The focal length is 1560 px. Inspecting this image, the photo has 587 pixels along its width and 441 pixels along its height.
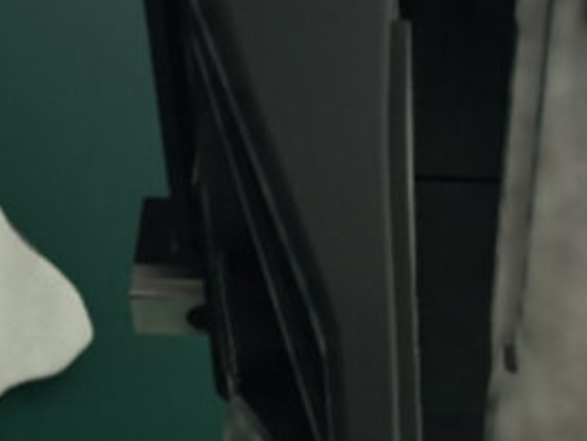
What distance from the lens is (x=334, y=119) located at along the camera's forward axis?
0.113m

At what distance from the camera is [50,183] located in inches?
19.26

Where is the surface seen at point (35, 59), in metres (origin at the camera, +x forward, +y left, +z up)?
(0.544, 0.090, 0.056)

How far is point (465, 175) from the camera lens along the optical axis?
0.566ft

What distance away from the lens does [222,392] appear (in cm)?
21.1

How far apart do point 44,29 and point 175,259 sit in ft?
1.227

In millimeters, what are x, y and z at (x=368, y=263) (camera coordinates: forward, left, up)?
(106, -5, -3)

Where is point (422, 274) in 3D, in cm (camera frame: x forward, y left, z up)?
(18.7, -1.5, -0.6)

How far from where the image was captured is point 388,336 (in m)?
0.102

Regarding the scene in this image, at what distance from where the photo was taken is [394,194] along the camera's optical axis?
0.358 feet

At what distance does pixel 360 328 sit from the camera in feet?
0.337

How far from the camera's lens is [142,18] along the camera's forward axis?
2.143 ft

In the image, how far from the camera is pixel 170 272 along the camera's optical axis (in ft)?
0.685
